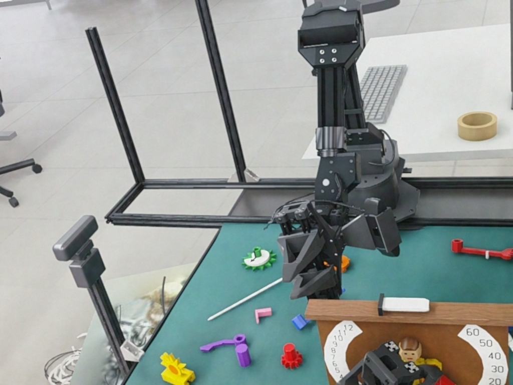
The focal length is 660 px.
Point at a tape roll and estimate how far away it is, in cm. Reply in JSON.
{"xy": [467, 131], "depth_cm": 159.6}
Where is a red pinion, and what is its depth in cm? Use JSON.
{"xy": [290, 352], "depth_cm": 104.0}
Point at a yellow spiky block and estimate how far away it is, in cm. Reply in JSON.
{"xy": [178, 373], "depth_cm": 105.8}
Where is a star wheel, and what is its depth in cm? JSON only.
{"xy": [265, 256], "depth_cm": 130.2}
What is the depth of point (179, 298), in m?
1.264
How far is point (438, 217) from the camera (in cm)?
132.4
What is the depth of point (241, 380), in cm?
104.7
